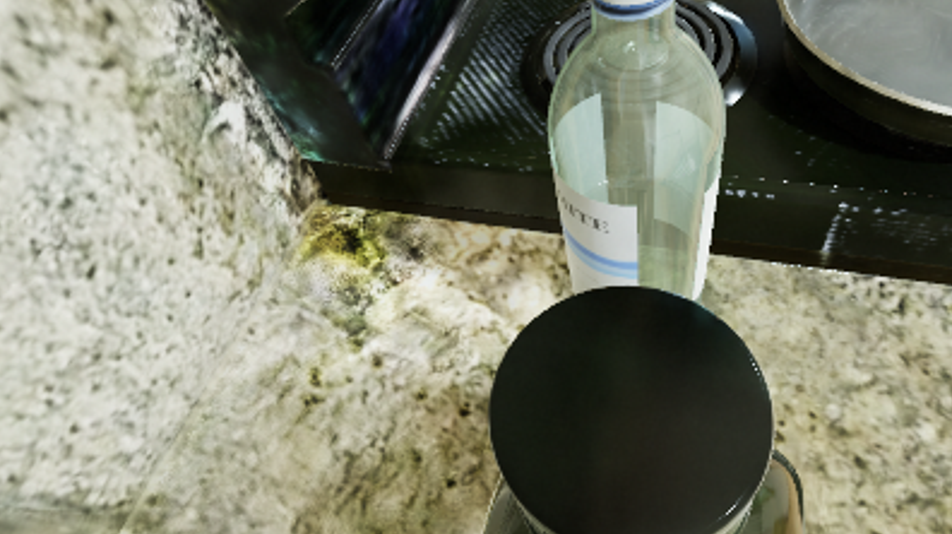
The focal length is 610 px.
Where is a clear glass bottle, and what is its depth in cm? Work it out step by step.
Position in the image: (650, 82)
Edge pixels: (555, 84), (720, 84)
Apparent size = 720 - 555 = 165 px
True size ≈ 6.4 cm
Distance from the camera = focal length * true size / apparent size = 610 * 6.4 / 165 = 23.7 cm
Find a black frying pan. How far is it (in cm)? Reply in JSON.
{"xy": [890, 39], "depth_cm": 44.9}
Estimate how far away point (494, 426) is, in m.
0.07
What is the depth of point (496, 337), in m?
0.43
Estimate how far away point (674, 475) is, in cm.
6.2
